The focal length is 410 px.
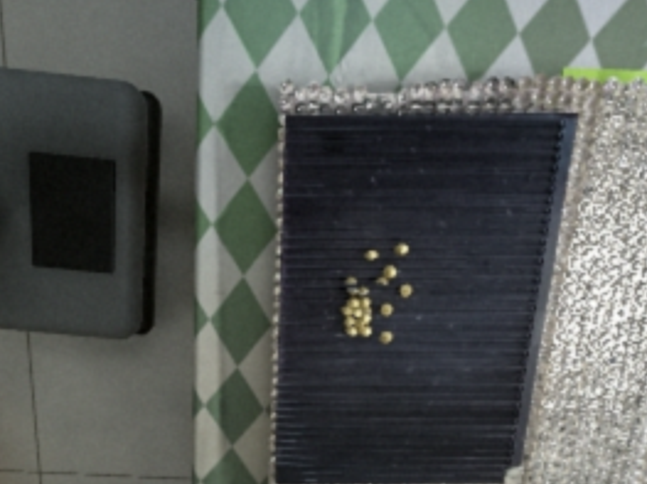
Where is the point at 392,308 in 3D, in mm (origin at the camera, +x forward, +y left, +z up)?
(221, -34, -39)

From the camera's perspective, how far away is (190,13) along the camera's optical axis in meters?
0.922

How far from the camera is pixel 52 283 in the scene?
692mm

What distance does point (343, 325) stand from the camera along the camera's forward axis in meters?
0.216

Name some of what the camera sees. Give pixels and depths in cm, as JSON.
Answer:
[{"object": "black grooved tray", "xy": [409, 178], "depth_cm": 22.1}]

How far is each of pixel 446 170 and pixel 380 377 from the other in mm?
110

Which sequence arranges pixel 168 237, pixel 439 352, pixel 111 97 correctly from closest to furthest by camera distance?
pixel 439 352
pixel 111 97
pixel 168 237

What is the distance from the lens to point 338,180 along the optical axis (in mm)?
215

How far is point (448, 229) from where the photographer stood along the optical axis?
224 mm

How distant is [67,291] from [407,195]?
2.349 feet

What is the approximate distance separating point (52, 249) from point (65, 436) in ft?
1.774

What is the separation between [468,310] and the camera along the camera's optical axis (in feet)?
0.743

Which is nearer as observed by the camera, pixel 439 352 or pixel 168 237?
pixel 439 352

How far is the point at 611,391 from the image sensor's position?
0.803 feet

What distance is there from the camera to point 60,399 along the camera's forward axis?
0.870 m

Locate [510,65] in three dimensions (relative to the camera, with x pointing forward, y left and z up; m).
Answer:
(0.257, -0.093, 0.085)

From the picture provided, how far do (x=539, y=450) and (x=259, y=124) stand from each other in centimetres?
24.9

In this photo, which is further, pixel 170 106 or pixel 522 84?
pixel 170 106
